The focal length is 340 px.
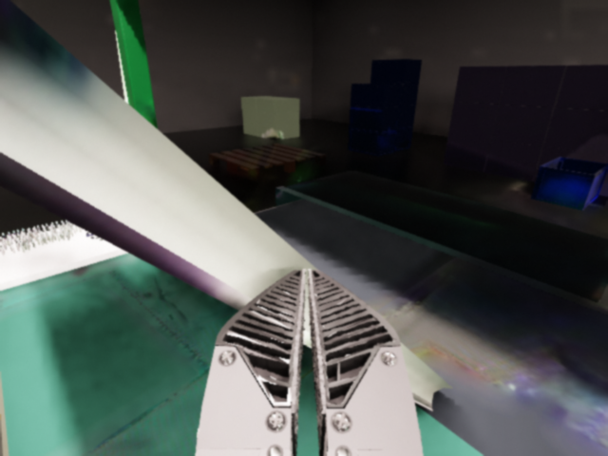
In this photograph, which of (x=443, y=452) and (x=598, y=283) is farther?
(x=598, y=283)

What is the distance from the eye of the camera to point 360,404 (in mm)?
91

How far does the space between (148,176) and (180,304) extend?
1.578 ft

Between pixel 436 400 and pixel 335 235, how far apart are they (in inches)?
18.33

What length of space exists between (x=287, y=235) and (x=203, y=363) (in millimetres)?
430

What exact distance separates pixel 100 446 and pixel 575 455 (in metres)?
0.48

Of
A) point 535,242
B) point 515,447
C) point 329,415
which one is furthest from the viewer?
point 535,242

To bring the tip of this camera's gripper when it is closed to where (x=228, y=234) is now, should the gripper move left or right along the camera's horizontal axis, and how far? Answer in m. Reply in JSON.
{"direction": "left", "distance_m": 0.031}

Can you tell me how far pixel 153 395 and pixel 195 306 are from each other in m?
0.16

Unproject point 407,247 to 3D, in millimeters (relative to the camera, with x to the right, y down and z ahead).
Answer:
(231, 44, 768)

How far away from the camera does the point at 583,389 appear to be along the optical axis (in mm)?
422

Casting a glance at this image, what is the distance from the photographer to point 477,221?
0.92 m

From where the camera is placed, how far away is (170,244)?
0.12 metres

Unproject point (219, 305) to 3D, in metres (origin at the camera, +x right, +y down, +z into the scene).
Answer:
(-0.133, 0.123, 0.542)

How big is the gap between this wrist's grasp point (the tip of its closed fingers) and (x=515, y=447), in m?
0.36

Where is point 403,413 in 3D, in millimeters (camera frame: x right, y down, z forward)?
(26, 48, 89)

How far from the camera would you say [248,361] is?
0.10m

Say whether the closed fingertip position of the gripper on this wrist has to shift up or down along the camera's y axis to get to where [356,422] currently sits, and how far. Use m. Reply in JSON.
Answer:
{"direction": "down", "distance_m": 0.028}

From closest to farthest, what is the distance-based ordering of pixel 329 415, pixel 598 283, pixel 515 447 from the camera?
pixel 329 415
pixel 515 447
pixel 598 283

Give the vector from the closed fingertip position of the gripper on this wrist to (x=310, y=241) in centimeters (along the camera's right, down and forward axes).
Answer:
(1.3, 1.1, 63.8)

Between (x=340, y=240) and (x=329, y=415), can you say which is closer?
(x=329, y=415)

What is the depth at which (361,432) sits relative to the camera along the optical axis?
0.09 meters

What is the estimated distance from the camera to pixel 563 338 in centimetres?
50.4

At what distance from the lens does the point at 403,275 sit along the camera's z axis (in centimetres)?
66.3

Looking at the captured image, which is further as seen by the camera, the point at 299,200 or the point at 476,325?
the point at 299,200

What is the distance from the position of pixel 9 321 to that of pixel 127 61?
1.789 feet

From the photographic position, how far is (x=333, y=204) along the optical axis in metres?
1.03
